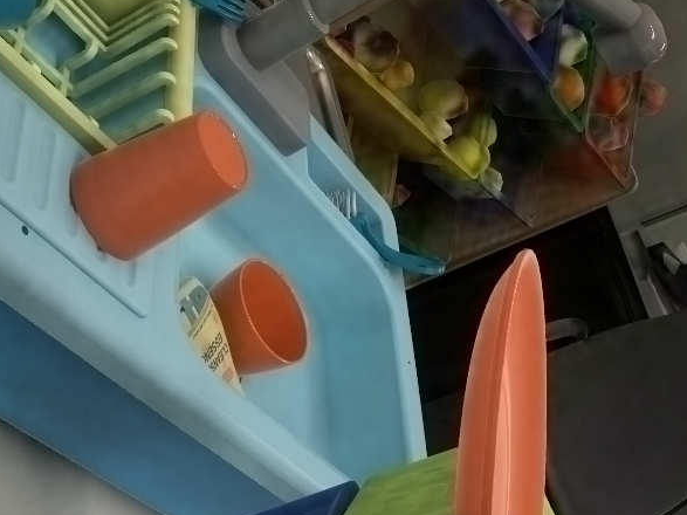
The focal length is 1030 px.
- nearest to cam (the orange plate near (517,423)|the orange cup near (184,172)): the orange plate
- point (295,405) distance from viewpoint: 581 millimeters
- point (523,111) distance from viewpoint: 1719 millimeters
